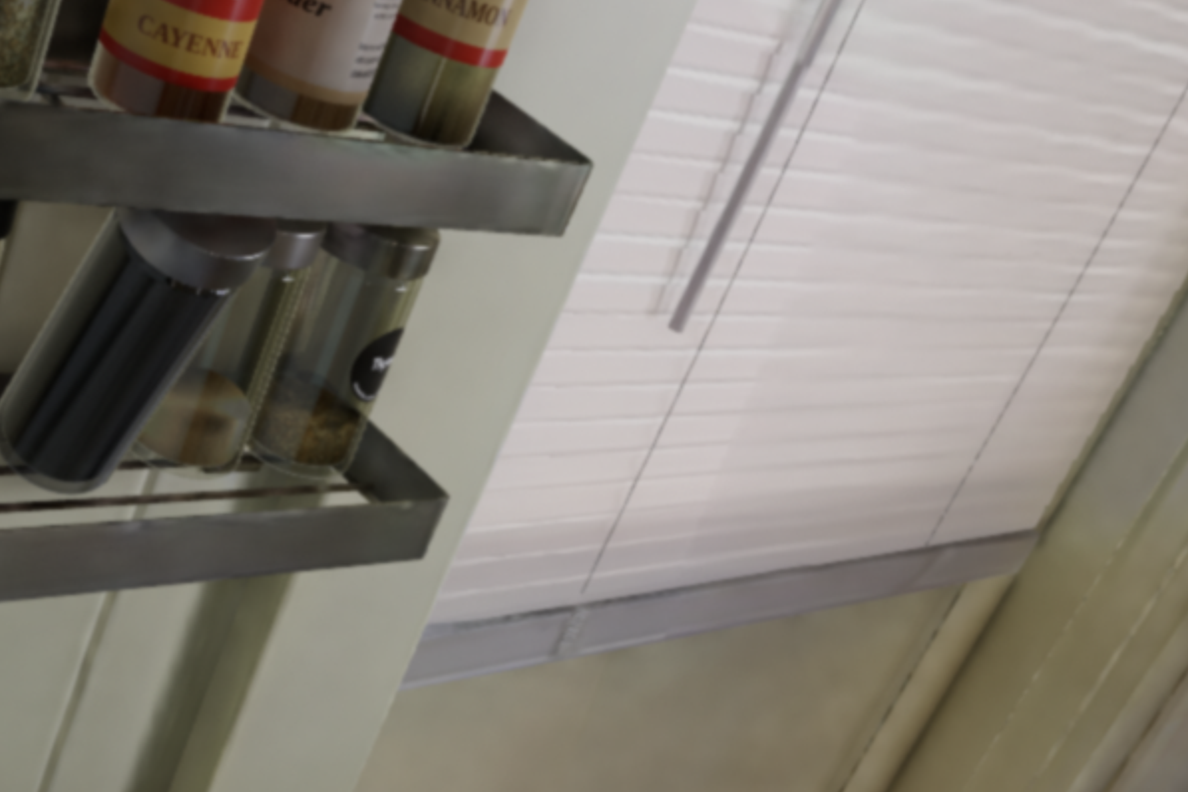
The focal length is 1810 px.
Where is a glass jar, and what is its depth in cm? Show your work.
Position in the image: (60, 434)
Opposite edges: (43, 326), (161, 401)
Span in pixels = √((161 − 43)² + (401 − 326)²) = 140 px
Physical span ≈ 4.0 cm
Distance from the camera = focal length × physical span ÷ span in pixels = 1810 × 4.0 ÷ 140 = 51.7 cm
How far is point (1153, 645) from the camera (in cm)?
143.3
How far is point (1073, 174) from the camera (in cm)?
112.9
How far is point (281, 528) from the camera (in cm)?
56.5
